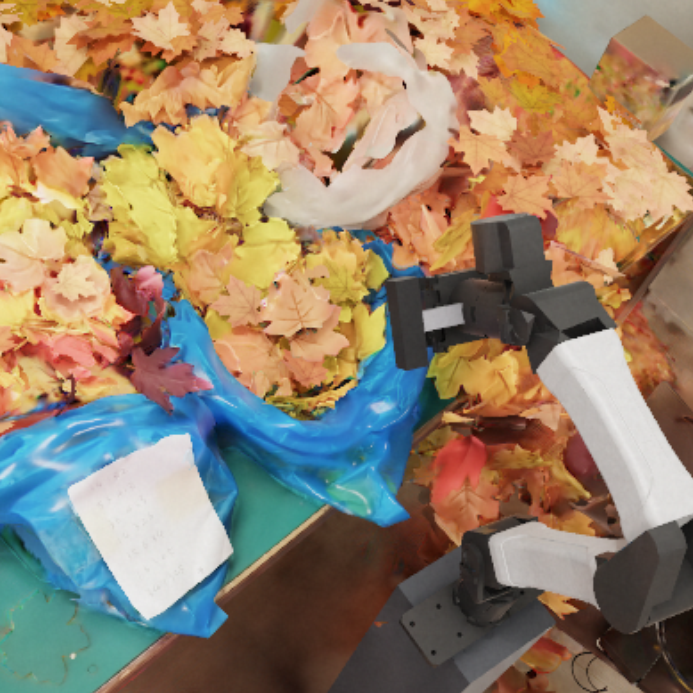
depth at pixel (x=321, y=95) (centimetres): 153
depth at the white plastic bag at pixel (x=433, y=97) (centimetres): 139
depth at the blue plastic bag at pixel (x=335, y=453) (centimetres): 130
